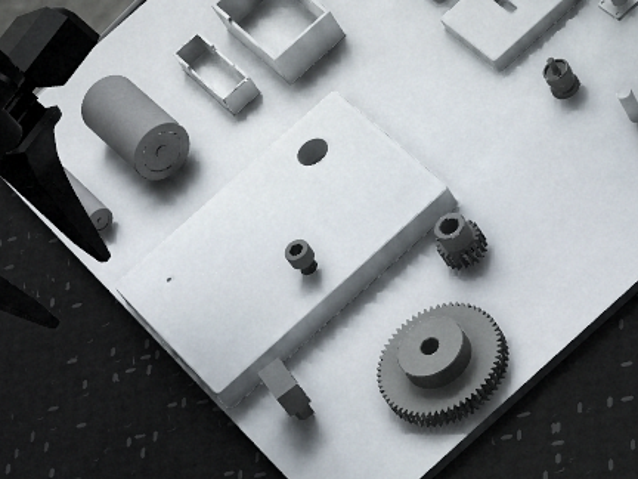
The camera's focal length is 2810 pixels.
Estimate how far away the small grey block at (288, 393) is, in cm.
136.2
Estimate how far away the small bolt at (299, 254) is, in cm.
136.7
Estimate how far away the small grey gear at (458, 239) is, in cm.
135.5
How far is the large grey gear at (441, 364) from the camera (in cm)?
130.2
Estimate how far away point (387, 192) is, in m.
1.369
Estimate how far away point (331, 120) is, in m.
1.412
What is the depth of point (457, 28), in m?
1.419
